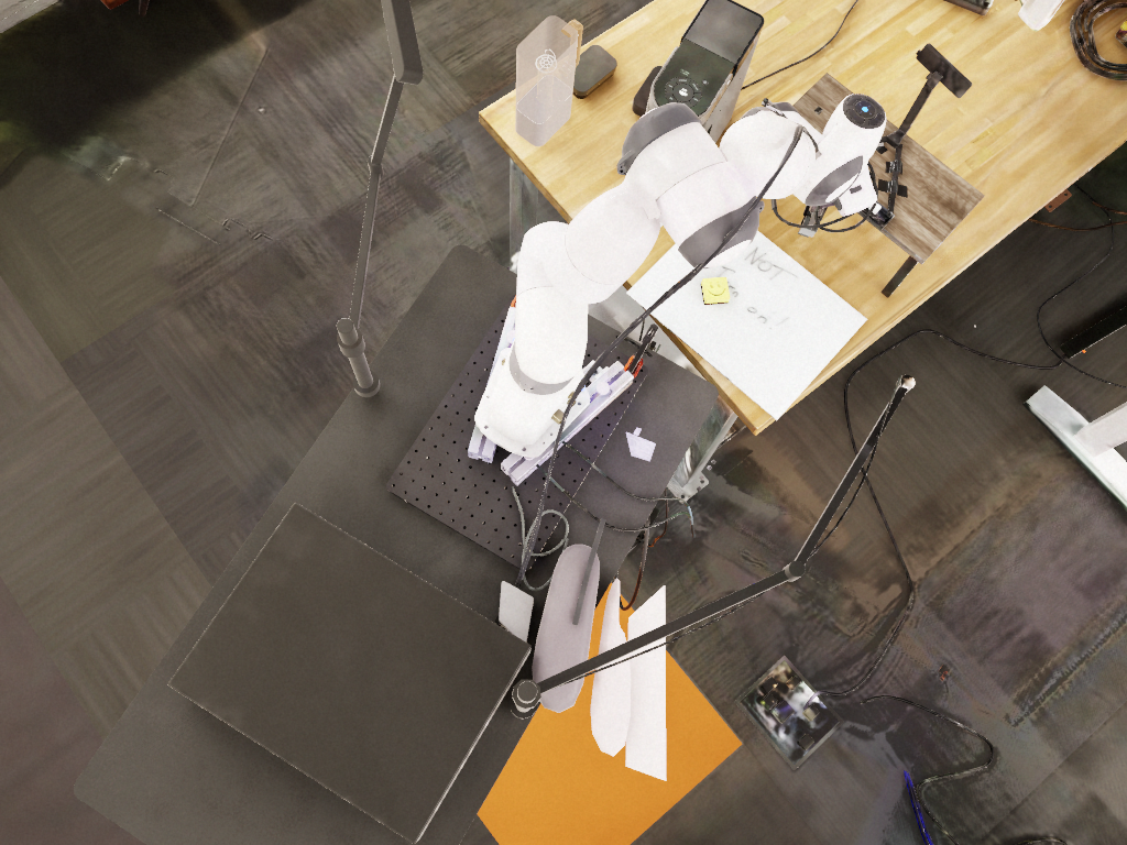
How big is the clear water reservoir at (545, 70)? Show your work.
Actual size ≈ 28.1 cm
Edge pixels: (537, 147), (552, 15)
Apparent size = √((552 − 537)² + (147 − 15)²) = 133 px
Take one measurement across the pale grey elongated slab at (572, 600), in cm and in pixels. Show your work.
Actual size ≈ 8.5 cm
Edge pixels: (547, 596), (595, 605)
Apparent size = √((595 − 547)² + (605 − 596)²) = 49 px
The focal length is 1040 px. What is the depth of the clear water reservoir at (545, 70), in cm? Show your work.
Distance = focal length × actual size / apparent size = 1040 × 28.1 / 133 = 219.7 cm
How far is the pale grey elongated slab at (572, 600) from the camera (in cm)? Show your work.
Distance = focal length × actual size / apparent size = 1040 × 8.5 / 49 = 180.4 cm
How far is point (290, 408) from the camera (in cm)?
278.5
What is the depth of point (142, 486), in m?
2.699
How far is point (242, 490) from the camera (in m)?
2.710
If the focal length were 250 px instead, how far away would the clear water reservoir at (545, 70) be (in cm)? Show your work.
Distance = focal length × actual size / apparent size = 250 × 28.1 / 133 = 52.8 cm
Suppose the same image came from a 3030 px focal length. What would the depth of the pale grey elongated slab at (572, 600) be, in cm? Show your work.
Distance = focal length × actual size / apparent size = 3030 × 8.5 / 49 = 525.6 cm
